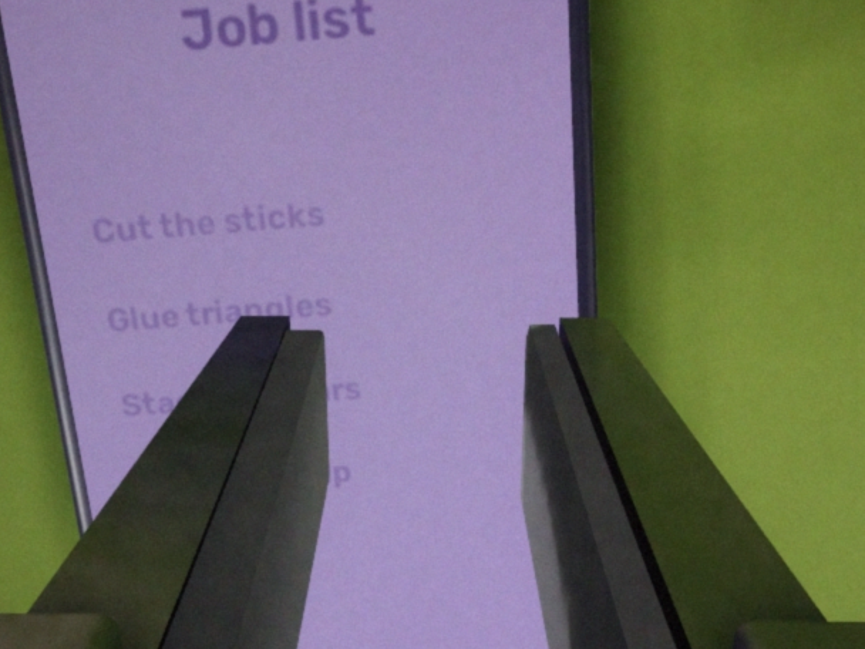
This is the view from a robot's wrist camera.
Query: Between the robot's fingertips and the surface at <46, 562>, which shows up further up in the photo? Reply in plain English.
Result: In the photo, the robot's fingertips appear further up.
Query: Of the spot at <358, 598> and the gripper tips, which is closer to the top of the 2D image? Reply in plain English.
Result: The gripper tips are nearer the top of the 2D image than the spot at <358, 598>.
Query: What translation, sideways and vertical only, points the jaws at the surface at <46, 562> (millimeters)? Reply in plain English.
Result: The alignment correction needed for the surface at <46, 562> in the tool frame is 57mm left and 49mm down.
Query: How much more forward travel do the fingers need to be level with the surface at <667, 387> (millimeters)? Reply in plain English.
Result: The remaining forward travel before the fingers are even with the surface at <667, 387> is 49mm.
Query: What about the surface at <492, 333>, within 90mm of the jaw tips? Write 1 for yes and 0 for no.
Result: 1
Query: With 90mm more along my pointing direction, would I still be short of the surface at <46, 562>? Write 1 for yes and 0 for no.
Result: 0
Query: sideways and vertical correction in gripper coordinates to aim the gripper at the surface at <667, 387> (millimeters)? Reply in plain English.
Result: Aligning the claw with the surface at <667, 387> in the gripper frame takes 35mm right and 21mm down.
